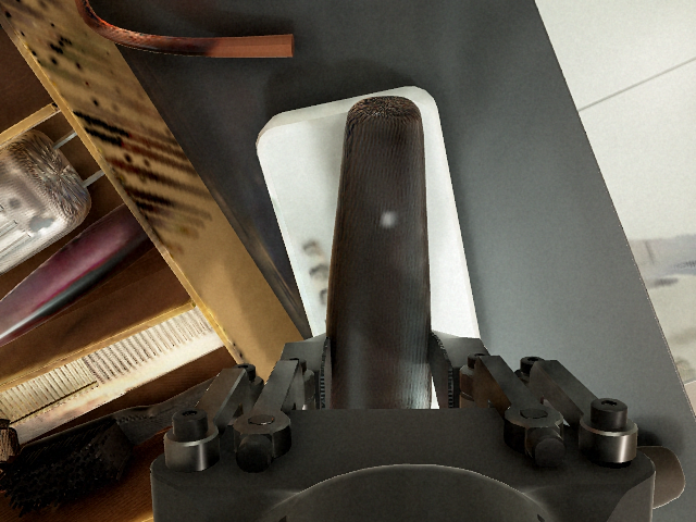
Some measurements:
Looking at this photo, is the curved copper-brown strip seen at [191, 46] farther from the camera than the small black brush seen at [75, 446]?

no

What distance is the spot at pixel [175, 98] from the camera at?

10.2 in

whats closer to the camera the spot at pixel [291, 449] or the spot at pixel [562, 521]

the spot at pixel [562, 521]

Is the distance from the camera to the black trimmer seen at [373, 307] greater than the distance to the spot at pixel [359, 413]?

yes

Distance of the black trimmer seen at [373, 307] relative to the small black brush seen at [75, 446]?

7.3 in

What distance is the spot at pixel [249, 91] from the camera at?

10.1 in

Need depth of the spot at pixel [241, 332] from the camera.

10.1 in

